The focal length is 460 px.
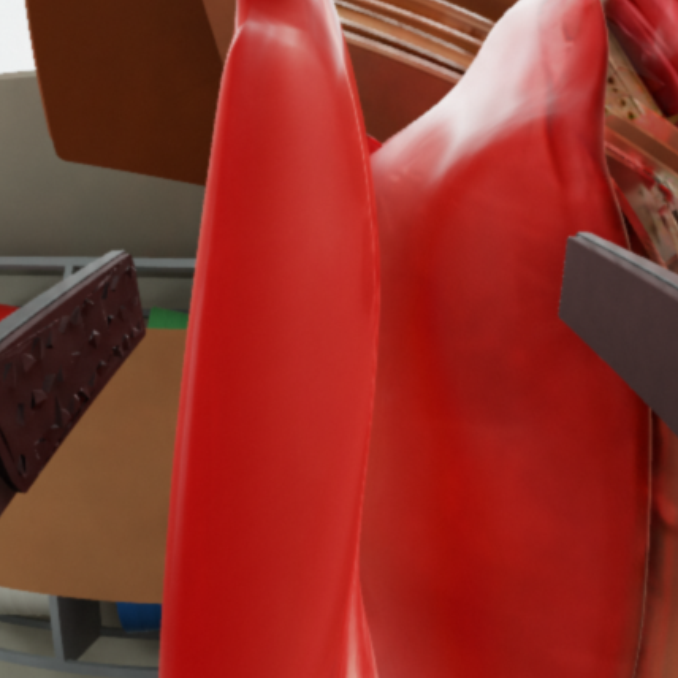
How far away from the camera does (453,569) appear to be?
0.438ft

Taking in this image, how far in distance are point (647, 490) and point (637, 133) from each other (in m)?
0.49

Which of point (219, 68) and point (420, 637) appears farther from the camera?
point (219, 68)

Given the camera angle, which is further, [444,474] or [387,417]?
[387,417]

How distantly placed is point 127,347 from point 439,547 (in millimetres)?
113

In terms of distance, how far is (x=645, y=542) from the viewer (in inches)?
3.91

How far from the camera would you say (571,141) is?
0.12 metres

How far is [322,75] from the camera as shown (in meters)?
0.06

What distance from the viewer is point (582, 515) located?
0.11 meters

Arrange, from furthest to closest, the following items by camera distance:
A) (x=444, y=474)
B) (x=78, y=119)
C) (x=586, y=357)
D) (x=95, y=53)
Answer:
(x=78, y=119) > (x=95, y=53) > (x=444, y=474) > (x=586, y=357)

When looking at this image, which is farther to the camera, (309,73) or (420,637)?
(420,637)

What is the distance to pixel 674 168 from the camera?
44.2cm

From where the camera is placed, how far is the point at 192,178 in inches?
29.26

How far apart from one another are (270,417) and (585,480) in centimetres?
10.0

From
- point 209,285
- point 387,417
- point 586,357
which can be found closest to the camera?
point 209,285

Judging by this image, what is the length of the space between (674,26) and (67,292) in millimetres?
639

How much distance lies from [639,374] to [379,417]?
0.396ft

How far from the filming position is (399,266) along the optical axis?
161mm

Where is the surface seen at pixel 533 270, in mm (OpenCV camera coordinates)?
(56, -19, 124)

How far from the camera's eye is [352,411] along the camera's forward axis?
7.3 cm

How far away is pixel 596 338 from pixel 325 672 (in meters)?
0.08

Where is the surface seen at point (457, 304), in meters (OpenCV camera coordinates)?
(0.036, -0.010, 0.138)

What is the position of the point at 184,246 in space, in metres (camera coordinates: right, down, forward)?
(-0.546, -0.319, 1.554)
